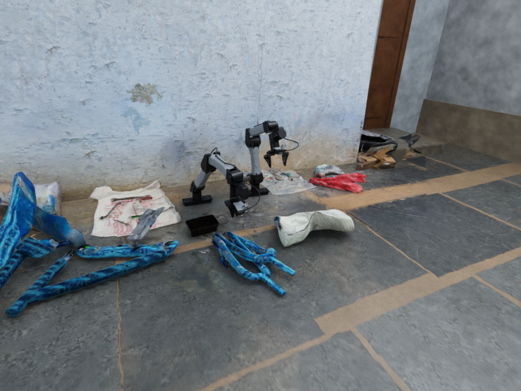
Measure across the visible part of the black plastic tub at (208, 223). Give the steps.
True size ≈ 17.5 cm
Edge pixels: (187, 229), (218, 221)
Size in pixels = sqrt((218 - 187)^2 + (229 - 221)^2) = 32 px
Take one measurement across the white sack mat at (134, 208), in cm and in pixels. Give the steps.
True size ≈ 47.9 cm
Edge pixels: (95, 213), (172, 204)
Size in pixels = sqrt((172 - 95)^2 + (213 - 204)^2) = 78 px
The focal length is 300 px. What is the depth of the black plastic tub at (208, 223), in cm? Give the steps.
Distance from the camera = focal length * true size / size in pixels = 300 * 17.5 / 32 = 164.1 cm
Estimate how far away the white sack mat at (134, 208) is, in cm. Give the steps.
Distance from the camera = focal length * true size / size in pixels = 300 * 47.9 / 78 = 184.2 cm
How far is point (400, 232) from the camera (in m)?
1.809
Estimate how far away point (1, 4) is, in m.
1.520
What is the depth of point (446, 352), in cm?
108.1
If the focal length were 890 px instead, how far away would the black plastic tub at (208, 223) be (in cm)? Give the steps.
Distance from the camera = focal length * true size / size in pixels = 890 * 17.5 / 32 = 486.7 cm
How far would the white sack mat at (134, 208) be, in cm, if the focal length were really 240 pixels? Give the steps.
Distance from the camera = focal length * true size / size in pixels = 240 * 47.9 / 78 = 147.4 cm
